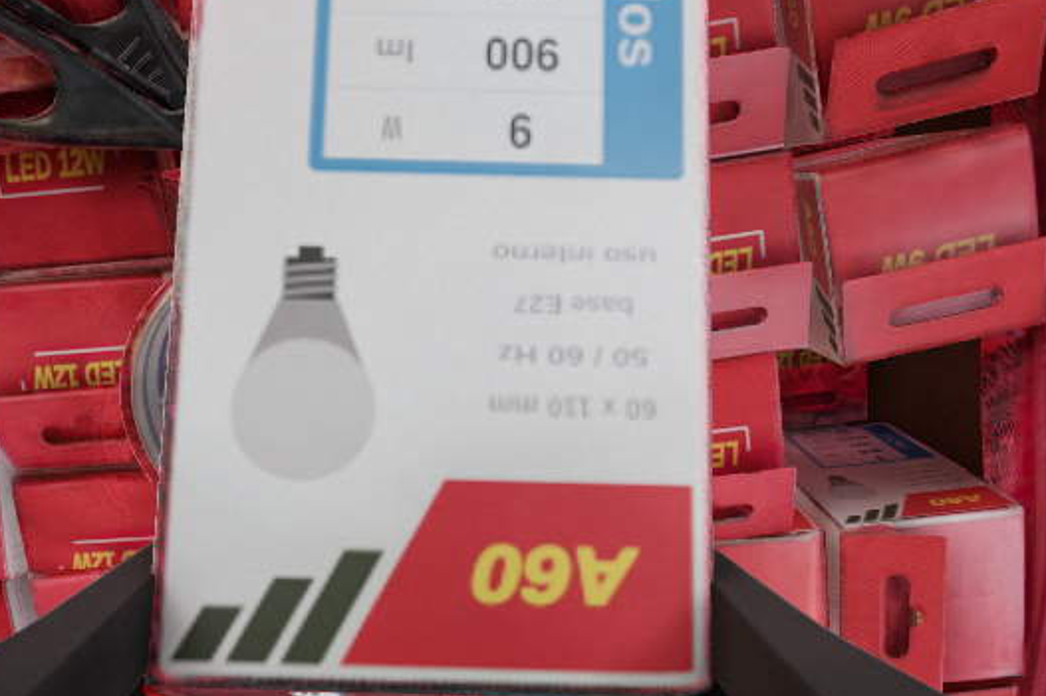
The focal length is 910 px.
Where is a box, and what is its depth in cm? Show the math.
Pixel: (360, 318)
Edge pixels: (174, 252), (710, 266)
Size in pixels = sqrt((710 - 174)^2 + (266 - 252)^2) = 536 px
Actual size ≈ 5.9 cm
Depth = focal length * actual size / size in pixels = 910 * 5.9 / 536 = 10.0 cm
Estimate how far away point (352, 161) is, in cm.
10.2
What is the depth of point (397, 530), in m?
0.096
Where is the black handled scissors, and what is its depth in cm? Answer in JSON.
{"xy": [135, 40], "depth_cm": 23.8}
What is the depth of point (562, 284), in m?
0.100
